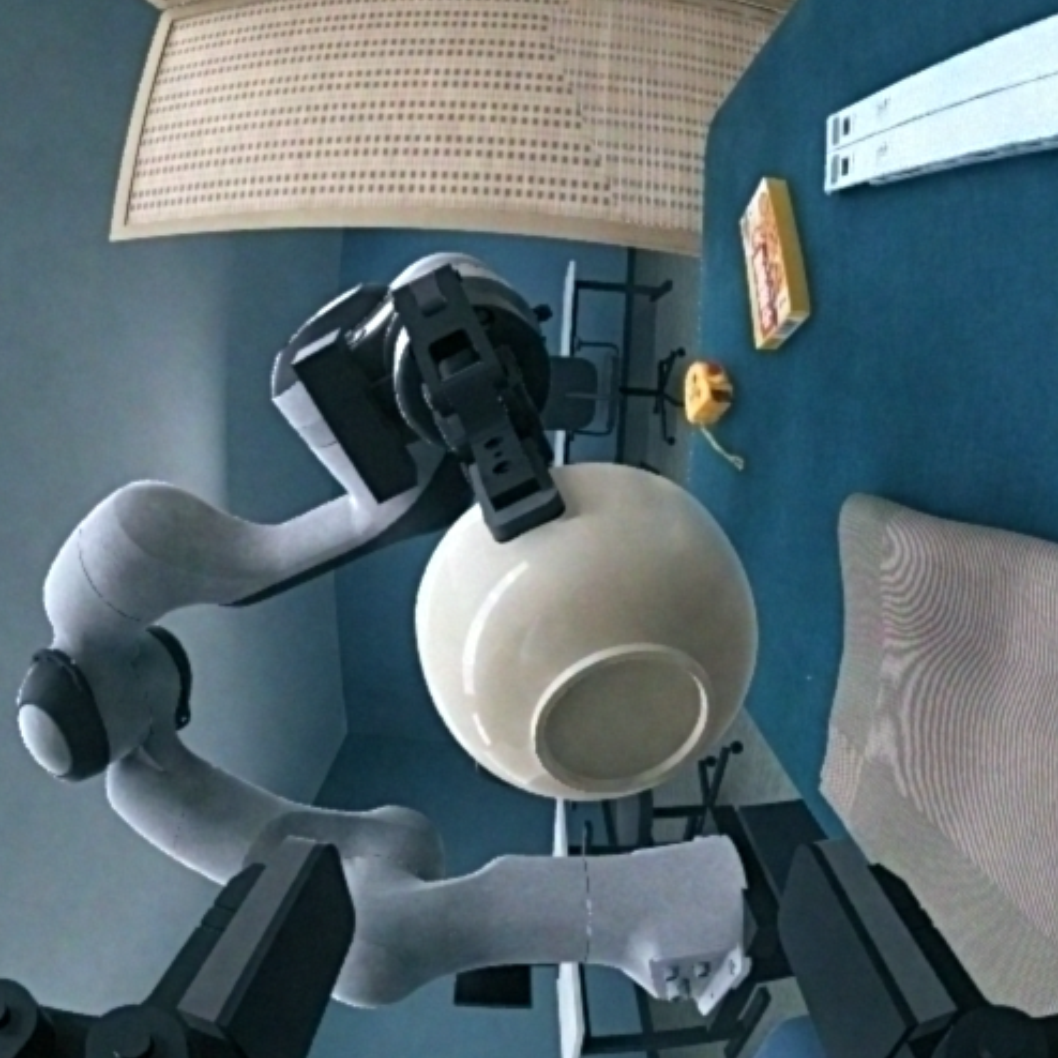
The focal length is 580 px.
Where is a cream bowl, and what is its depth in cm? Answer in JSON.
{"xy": [598, 679], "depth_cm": 14.4}
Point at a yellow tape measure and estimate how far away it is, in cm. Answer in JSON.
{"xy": [709, 393], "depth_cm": 62.4}
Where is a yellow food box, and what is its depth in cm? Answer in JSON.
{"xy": [774, 279], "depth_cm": 46.5}
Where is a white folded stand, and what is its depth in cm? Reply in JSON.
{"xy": [1031, 103], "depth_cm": 15.8}
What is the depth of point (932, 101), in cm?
22.6
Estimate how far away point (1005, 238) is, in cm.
21.2
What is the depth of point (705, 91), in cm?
74.8
